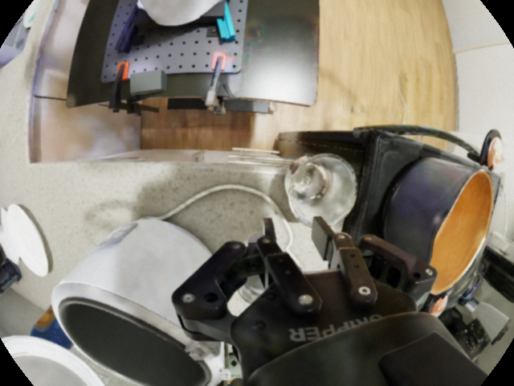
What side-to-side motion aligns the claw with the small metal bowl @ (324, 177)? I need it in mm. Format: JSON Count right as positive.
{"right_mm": 91}
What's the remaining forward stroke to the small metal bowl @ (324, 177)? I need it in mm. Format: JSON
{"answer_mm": 180}
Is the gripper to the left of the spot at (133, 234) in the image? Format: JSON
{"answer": false}
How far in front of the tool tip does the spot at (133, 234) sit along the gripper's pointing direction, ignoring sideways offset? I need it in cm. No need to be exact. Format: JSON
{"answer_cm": 8}
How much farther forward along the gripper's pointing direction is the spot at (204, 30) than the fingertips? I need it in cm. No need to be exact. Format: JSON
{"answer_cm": 21}
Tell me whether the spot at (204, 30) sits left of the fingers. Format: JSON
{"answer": true}
